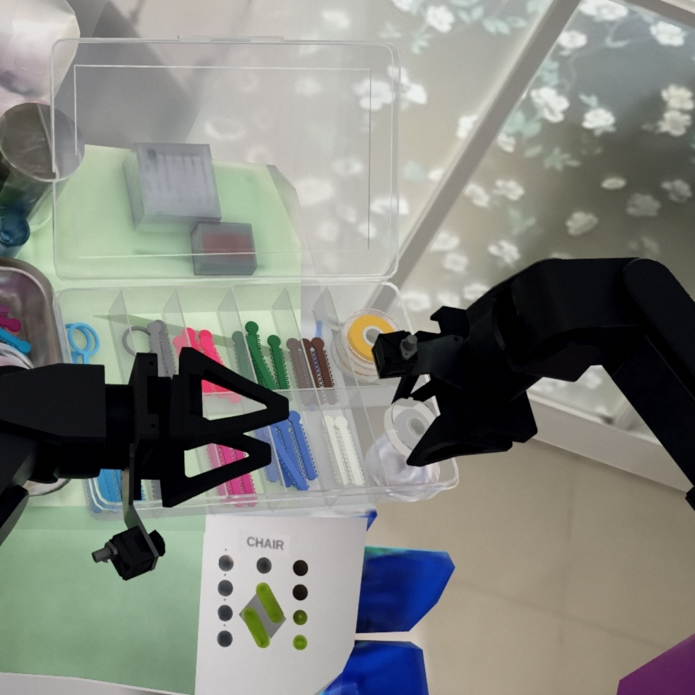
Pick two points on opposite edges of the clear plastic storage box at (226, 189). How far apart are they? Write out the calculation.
Physical size ≈ 18.7 cm
Edges: (225, 36), (227, 280)
Size in the image = sqrt((227 - 225)^2 + (280 - 36)^2) = 244 px
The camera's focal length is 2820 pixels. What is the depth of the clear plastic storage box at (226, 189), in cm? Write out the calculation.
Distance from the camera = focal length * physical size / size in the image = 2820 * 18.7 / 244 = 216.1 cm
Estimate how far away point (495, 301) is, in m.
2.028
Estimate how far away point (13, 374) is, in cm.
183.2
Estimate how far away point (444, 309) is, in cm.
206.9
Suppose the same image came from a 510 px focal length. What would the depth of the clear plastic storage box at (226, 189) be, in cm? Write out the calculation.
Distance from the camera = focal length * physical size / size in the image = 510 * 18.7 / 244 = 39.1 cm
